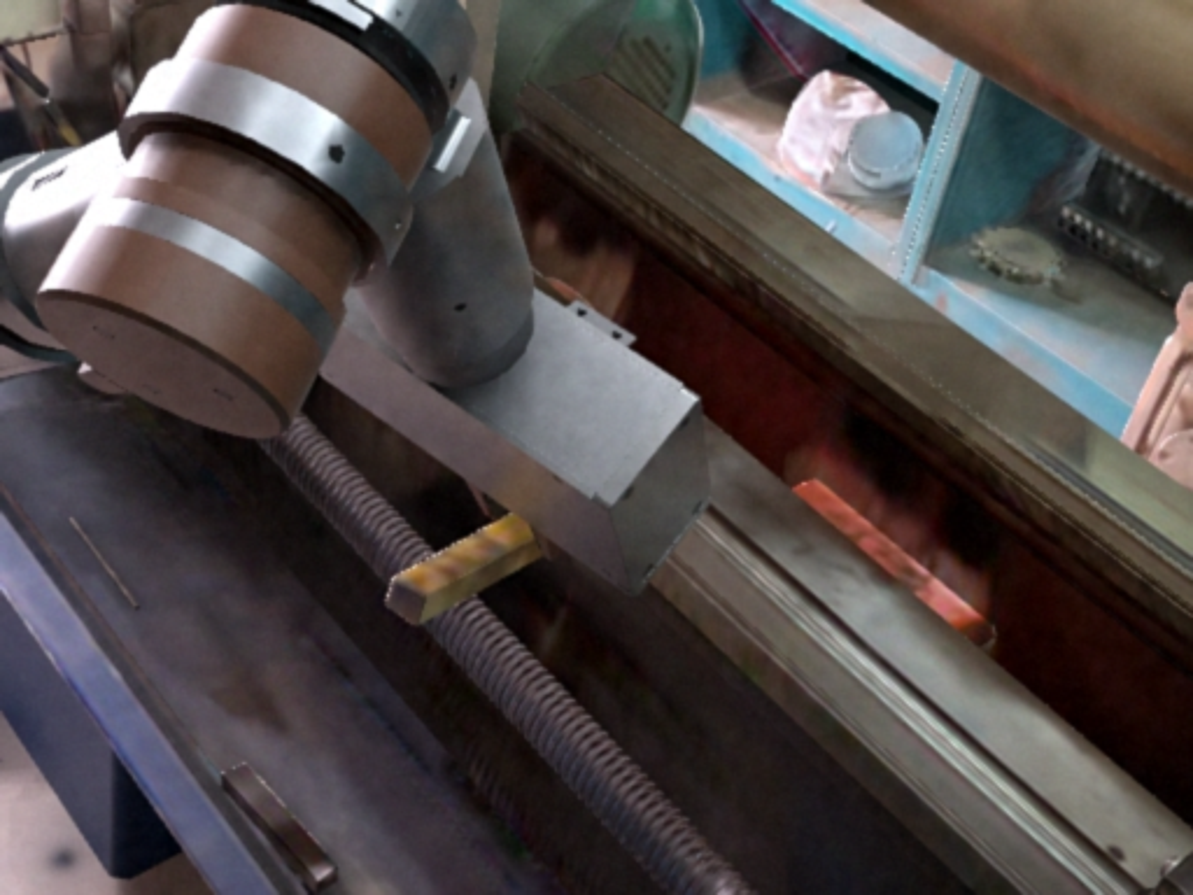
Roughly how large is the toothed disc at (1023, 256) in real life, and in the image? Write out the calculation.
Physical size ≈ 8.9 cm
Edge pixels: (984, 237), (1054, 272)
Size in the image = sqrt((1054 - 984)^2 + (272 - 237)^2) = 78 px
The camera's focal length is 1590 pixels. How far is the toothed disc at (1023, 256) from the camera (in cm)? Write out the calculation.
Distance from the camera = focal length * physical size / size in the image = 1590 * 8.9 / 78 = 181.4 cm
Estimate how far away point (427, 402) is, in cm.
48.9
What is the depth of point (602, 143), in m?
1.009
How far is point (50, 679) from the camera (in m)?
1.480
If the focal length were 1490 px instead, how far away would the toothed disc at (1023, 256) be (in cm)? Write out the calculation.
Distance from the camera = focal length * physical size / size in the image = 1490 * 8.9 / 78 = 170.0 cm
